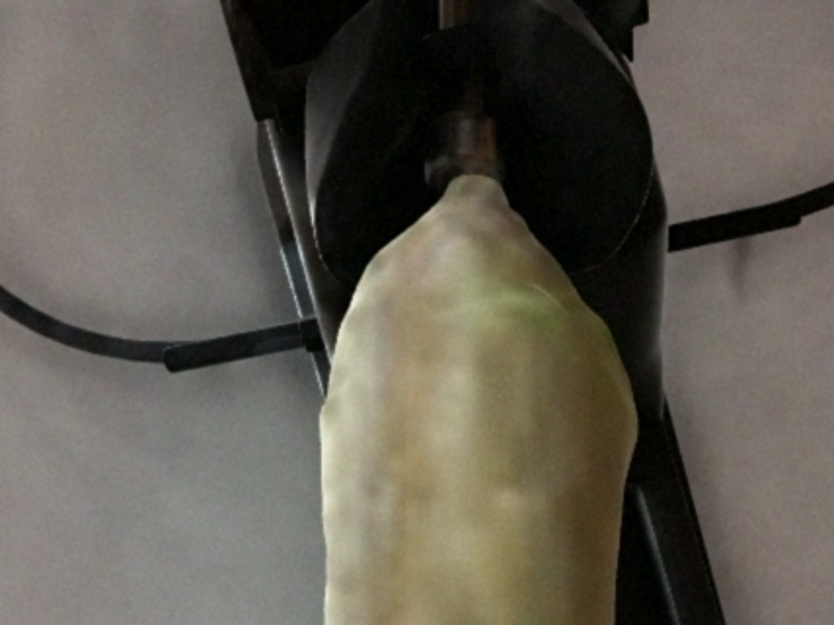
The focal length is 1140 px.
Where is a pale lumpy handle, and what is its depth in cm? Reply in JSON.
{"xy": [453, 491], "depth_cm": 12.8}
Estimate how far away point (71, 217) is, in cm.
26.3
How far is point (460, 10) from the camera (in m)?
0.17
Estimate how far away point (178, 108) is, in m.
0.27
